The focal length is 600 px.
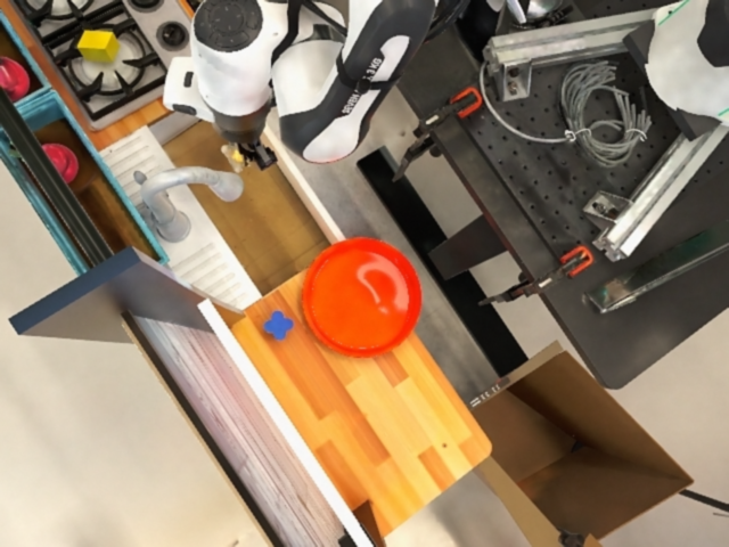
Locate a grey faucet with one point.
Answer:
(195, 174)

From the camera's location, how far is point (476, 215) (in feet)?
5.132

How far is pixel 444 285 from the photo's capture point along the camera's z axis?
4.900ft

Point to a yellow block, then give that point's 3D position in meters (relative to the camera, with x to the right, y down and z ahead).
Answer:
(105, 48), at (-0.372, -0.323, 0.858)

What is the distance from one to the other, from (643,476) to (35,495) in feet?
4.334

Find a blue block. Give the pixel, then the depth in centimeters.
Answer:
[281, 326], 86.3 centimeters

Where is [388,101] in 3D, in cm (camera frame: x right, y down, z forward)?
(6.5, -45.3, 157.7)

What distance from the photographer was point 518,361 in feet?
4.887

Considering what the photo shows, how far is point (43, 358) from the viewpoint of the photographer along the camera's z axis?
1397 millimetres

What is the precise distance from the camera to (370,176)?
4.951 feet

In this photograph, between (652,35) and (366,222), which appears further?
(366,222)

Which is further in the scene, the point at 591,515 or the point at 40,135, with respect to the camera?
the point at 591,515

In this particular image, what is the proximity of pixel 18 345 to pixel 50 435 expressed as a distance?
222 millimetres

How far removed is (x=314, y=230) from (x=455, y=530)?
2.879 ft

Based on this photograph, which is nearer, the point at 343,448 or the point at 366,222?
the point at 343,448

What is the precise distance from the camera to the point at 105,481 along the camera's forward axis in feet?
4.523

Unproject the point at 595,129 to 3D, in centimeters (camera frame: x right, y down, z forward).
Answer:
(32.7, -20.5, 84.8)

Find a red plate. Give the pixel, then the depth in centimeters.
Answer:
(361,278), 92.3 centimeters

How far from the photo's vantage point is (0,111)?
41.1cm

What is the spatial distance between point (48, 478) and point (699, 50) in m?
1.495

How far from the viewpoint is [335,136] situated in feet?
2.090
